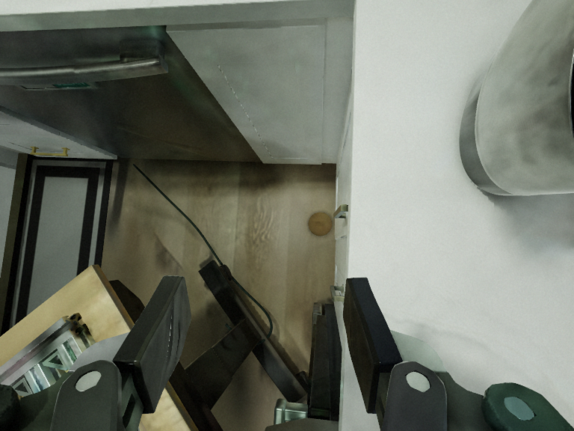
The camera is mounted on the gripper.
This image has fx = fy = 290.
Distance to the round brown disc located at x=319, y=219 exceeds distance to point x=48, y=426 by how much? 45.4 in.
Where along the depth axis is point x=471, y=334, counting from the camera? 11.3 in.
How far off is point x=48, y=426 from the round brown disc located at x=319, y=219? 46.0 in.
9 in — is point x=531, y=301 closer than that to the camera? No.
Say the depth of point x=466, y=95. 12.1 in.
